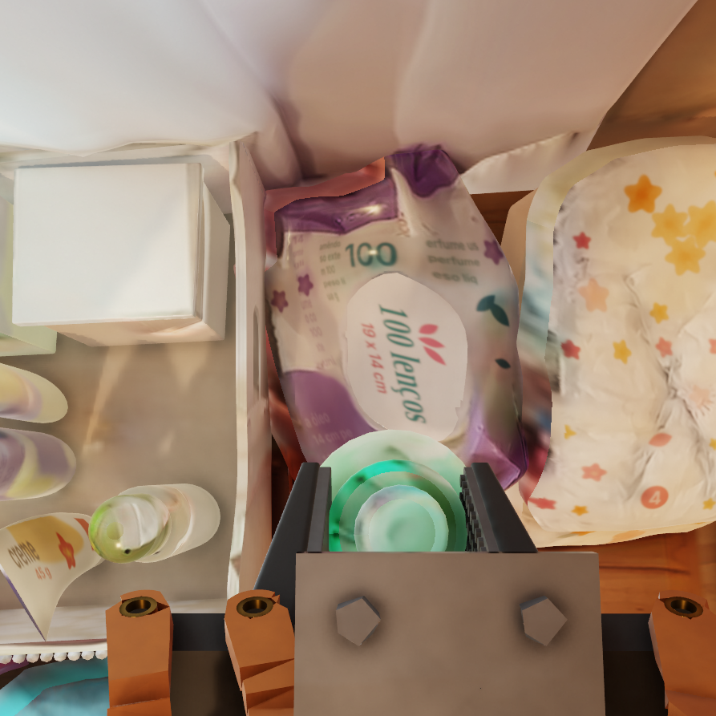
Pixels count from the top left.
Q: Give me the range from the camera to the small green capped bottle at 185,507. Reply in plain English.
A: 0.381 m.
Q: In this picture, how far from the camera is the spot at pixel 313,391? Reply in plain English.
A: Roughly 0.447 m.
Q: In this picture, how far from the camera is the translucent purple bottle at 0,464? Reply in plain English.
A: I'd say 0.368 m.
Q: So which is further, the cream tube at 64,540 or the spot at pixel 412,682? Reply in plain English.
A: Looks like the cream tube at 64,540.
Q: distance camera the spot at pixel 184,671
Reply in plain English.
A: The spot at pixel 184,671 sits about 0.127 m away.
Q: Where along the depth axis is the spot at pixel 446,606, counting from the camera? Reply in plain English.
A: That's 0.070 m.
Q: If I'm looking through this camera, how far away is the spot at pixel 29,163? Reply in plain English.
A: Looks like 0.386 m.
